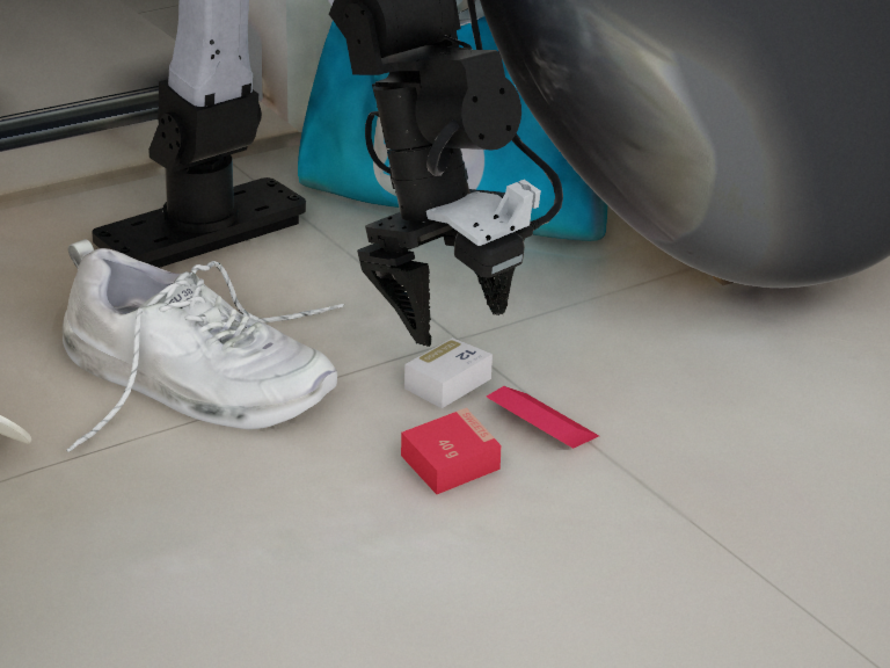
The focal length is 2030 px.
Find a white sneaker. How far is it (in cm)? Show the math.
Position in the image: (190, 372)
Opposite edges: (164, 403), (212, 291)
Span in pixels = √((212 - 164)² + (403 - 291)²) = 122 px
True span ≈ 10.4 cm
Depth = focal length × true span / span in pixels = 2030 × 10.4 / 122 = 173.0 cm
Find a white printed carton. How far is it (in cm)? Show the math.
Position in the image: (428, 376)
Opposite edges: (412, 393), (483, 350)
Span in pixels = √((483 - 412)² + (393 - 350)²) = 83 px
True span ≈ 6.9 cm
Depth = focal length × true span / span in pixels = 2030 × 6.9 / 83 = 168.8 cm
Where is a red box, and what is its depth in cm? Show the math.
Position in the image: (450, 449)
Opposite edges: (411, 466), (491, 434)
Span in pixels = √((491 - 411)² + (466 - 434)²) = 86 px
True span ≈ 6.7 cm
Depth = focal length × true span / span in pixels = 2030 × 6.7 / 86 = 158.2 cm
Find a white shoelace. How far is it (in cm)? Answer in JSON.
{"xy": [88, 435], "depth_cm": 160.4}
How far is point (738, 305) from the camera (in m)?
1.82
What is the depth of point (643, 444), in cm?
162.2
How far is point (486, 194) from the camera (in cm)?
158.0
